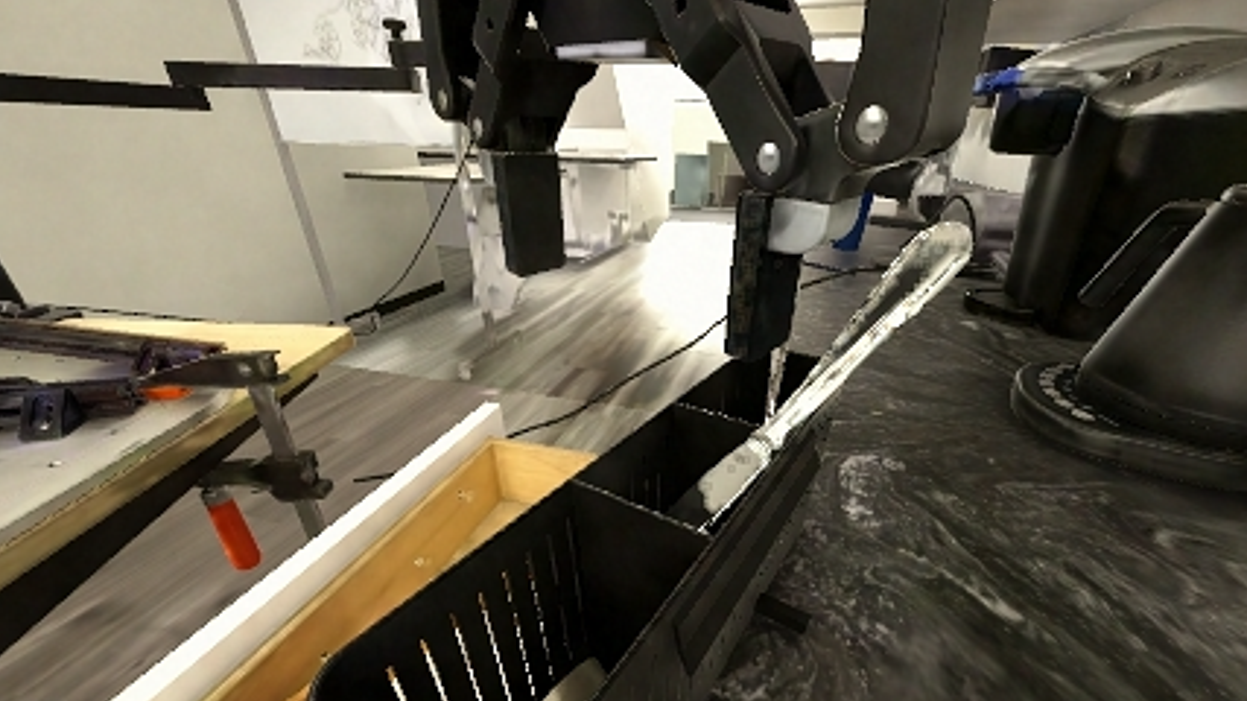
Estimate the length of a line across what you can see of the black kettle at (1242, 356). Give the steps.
True size ~ 17.1 cm
Endpoints: (1242, 205), (1242, 451)
Apparent size = 451 - 205 = 246 px
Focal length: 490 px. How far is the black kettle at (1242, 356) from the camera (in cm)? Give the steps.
Depth = focal length * true size / apparent size = 490 * 17.1 / 246 = 34.1 cm
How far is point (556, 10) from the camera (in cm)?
11.3
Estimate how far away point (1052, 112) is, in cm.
59.0
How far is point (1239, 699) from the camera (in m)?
0.23
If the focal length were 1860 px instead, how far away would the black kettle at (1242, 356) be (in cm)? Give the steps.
Depth = focal length * true size / apparent size = 1860 * 17.1 / 246 = 129.3 cm
